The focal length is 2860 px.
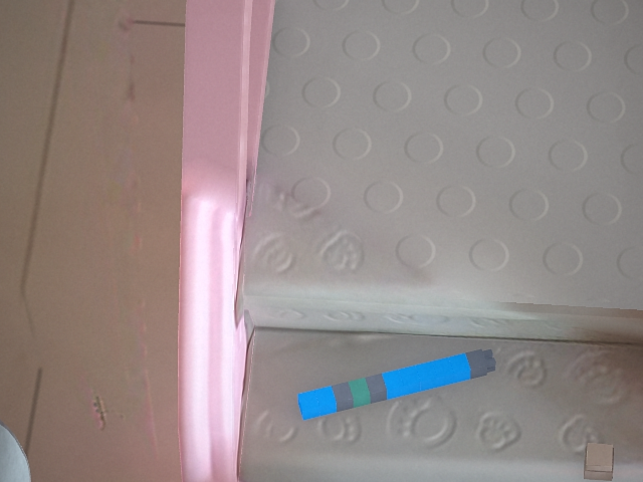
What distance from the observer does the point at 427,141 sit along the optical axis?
2114mm

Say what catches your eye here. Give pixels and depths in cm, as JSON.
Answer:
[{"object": "block", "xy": [596, 469], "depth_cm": 208.8}]

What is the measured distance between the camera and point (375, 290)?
204.9 centimetres

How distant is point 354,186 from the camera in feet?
6.872

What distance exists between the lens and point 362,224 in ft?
6.814

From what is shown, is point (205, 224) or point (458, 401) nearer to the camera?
point (205, 224)

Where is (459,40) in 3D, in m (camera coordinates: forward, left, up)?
(2.161, -0.104, 0.152)

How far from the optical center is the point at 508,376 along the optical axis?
214.9 centimetres

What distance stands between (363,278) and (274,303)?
7.3cm

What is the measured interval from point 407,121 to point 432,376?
0.627 ft

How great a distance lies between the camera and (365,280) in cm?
205.2

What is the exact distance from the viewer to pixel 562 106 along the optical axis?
83.72 inches

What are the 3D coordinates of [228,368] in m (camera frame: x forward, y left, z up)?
(2.017, 0.066, -0.090)

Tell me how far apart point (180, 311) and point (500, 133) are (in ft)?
0.943

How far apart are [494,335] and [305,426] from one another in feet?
0.517

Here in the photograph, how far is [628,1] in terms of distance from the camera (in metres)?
2.176
